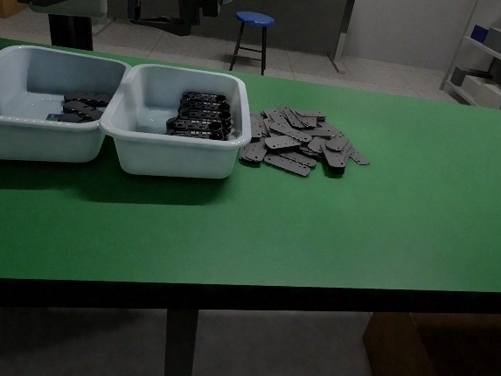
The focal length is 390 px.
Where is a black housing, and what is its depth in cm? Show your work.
Position in the image: (179, 122)
Endpoints: (166, 123), (221, 125)
Apparent size = √((221 - 166)² + (125 - 123)²) = 55 px
Physical size ≈ 8.5 cm
Depth = focal length · physical size / apparent size = 390 · 8.5 / 55 = 60.3 cm
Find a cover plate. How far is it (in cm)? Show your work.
Position in the image: (288, 165)
Endpoints: (265, 156), (309, 173)
Apparent size = √((309 - 265)² + (173 - 156)²) = 47 px
Physical size ≈ 8.4 cm
Depth = focal length · physical size / apparent size = 390 · 8.4 / 47 = 69.7 cm
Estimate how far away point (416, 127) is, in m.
0.955
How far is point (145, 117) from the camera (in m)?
0.722
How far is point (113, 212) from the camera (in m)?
0.502
